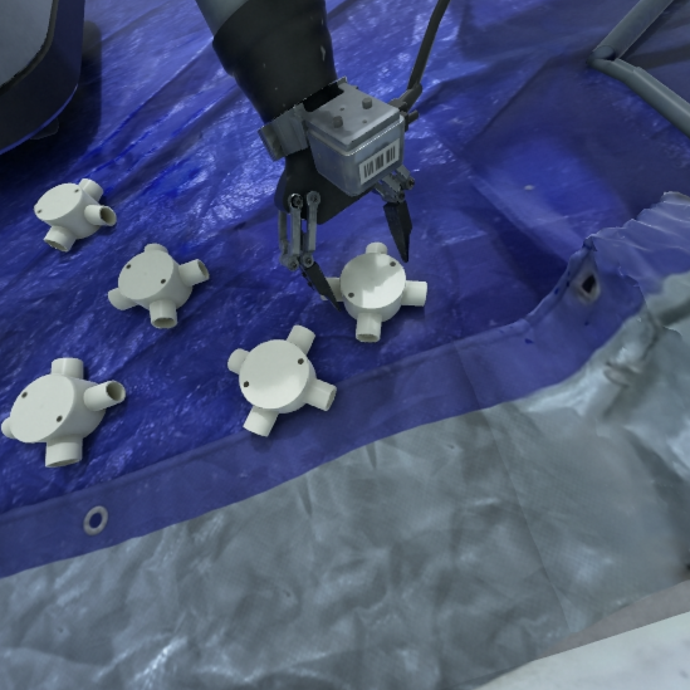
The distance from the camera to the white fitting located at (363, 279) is 26.8 cm.
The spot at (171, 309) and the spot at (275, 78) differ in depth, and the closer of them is the spot at (275, 78).
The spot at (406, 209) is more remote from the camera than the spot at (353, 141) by 10.9 cm.
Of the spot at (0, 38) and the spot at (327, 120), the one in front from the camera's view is the spot at (327, 120).
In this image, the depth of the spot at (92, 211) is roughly 36.3 cm.
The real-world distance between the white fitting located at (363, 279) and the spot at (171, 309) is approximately 22.0 cm.
